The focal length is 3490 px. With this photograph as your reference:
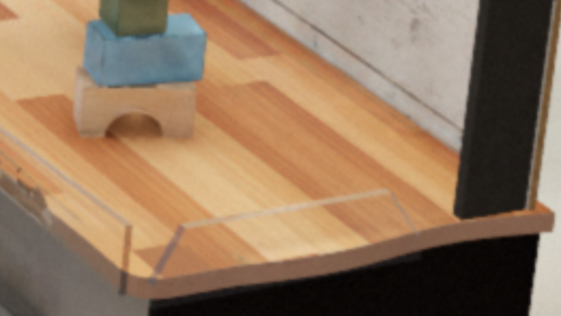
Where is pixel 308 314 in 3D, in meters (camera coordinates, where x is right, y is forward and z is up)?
(0.014, 1.813, -0.081)

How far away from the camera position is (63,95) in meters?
1.949

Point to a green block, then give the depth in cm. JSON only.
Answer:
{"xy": [119, 20], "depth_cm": 187.6}

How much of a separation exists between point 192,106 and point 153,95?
0.074 ft

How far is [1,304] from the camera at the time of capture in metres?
1.888

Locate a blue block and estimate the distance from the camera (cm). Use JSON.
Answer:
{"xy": [149, 52], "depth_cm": 188.9}

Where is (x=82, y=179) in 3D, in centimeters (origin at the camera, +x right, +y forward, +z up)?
(-10.5, 184.9, -1.1)

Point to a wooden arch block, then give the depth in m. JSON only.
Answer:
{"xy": [177, 99], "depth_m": 1.899}

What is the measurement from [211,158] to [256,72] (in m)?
0.129

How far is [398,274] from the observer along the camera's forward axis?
1.834 m

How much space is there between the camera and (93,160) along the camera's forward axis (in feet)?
6.145

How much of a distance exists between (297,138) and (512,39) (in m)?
0.165

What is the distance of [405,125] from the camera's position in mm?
1955

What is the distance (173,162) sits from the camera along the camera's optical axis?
74.02 inches

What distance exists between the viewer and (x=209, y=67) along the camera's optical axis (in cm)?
200.6

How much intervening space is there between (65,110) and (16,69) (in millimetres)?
61

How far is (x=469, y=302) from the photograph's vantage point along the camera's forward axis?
1869 mm
